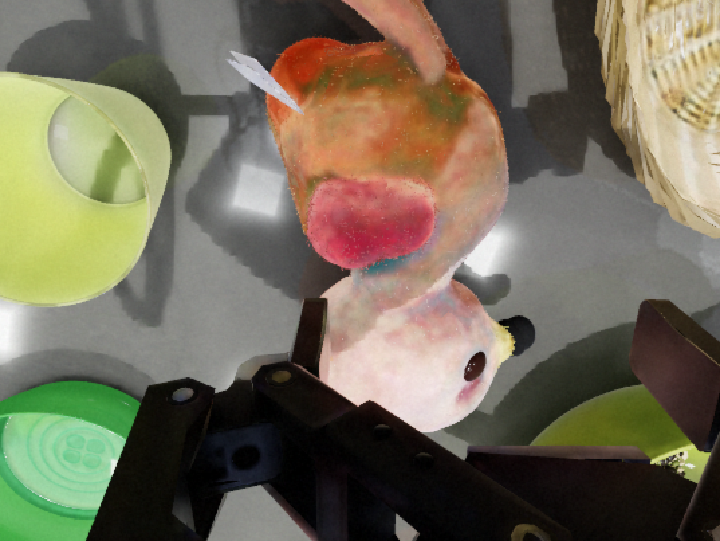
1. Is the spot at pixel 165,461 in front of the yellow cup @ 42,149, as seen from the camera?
Yes
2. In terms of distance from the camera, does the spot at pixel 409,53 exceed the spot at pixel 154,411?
Yes
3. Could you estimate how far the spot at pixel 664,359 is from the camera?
It's about 5.7 inches away.
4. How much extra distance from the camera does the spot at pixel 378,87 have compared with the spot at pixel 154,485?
The spot at pixel 378,87 is 4.4 inches farther back.
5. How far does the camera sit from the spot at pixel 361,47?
Maybe 8.2 inches.
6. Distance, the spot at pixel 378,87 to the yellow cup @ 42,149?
Approximately 6.2 inches.
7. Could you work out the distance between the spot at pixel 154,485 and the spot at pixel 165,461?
That's roughly 0.2 inches.
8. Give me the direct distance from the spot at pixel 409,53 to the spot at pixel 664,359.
I get 5.0 inches.
